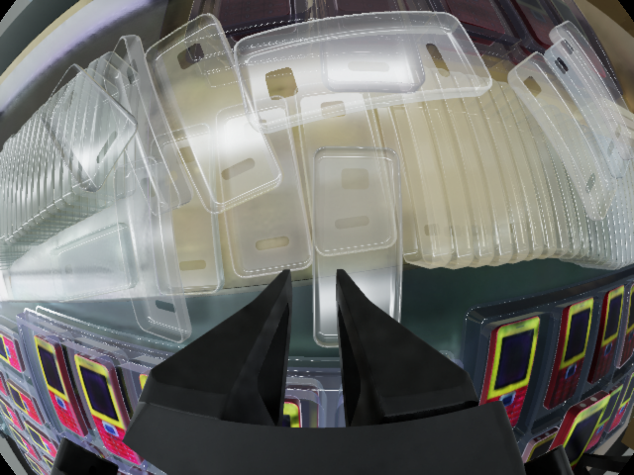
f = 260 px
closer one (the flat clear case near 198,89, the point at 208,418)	the point at 208,418
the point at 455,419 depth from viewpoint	0.03 meters
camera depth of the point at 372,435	0.03 meters
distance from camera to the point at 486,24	0.13 meters
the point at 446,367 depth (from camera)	0.04 meters
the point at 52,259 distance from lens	0.18 meters
